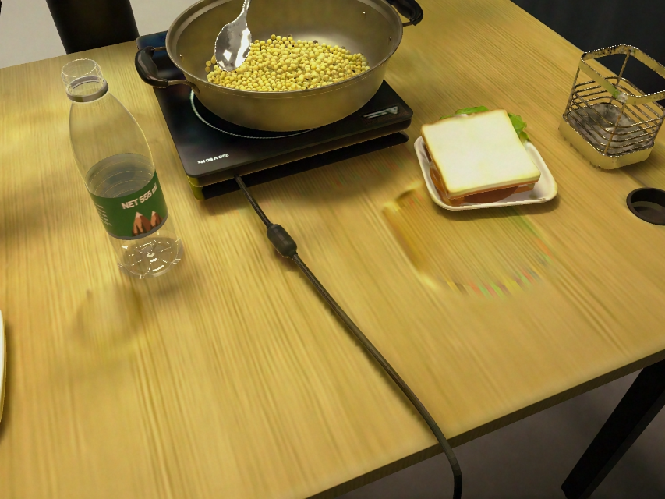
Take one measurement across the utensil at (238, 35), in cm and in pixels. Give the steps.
True size: about 3.0 cm
Edges: (218, 35), (251, 35)
Apparent size = 251 - 218 = 33 px
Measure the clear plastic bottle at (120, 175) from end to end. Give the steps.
True size: about 22.2 cm
Edges: (74, 60), (160, 275)
Apparent size = sqrt((160 - 74)^2 + (275 - 60)^2) = 232 px
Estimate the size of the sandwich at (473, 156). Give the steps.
True size: about 10.9 cm
Edges: (429, 169), (521, 143)
Apparent size = sqrt((521 - 429)^2 + (169 - 143)^2) = 96 px
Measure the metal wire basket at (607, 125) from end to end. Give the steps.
True size: about 13.9 cm
Edges: (589, 160), (641, 50)
Apparent size = sqrt((641 - 589)^2 + (160 - 50)^2) = 122 px
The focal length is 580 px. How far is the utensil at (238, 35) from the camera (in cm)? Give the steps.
Depth = focal length * true size / apparent size = 580 * 3.0 / 33 = 52.7 cm
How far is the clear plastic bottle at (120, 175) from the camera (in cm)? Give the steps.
Depth = focal length * true size / apparent size = 580 * 22.2 / 232 = 55.5 cm
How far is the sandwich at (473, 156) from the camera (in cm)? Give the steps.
Depth = focal length * true size / apparent size = 580 * 10.9 / 96 = 65.9 cm
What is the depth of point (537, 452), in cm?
123.2
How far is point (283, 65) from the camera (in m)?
0.76
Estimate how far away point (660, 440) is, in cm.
124.2
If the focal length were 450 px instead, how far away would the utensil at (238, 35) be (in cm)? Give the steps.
Depth = focal length * true size / apparent size = 450 * 3.0 / 33 = 40.9 cm
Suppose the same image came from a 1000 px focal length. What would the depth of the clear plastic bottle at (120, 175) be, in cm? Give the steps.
Depth = focal length * true size / apparent size = 1000 * 22.2 / 232 = 95.7 cm
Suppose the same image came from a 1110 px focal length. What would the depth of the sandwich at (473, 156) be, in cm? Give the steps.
Depth = focal length * true size / apparent size = 1110 * 10.9 / 96 = 126.0 cm
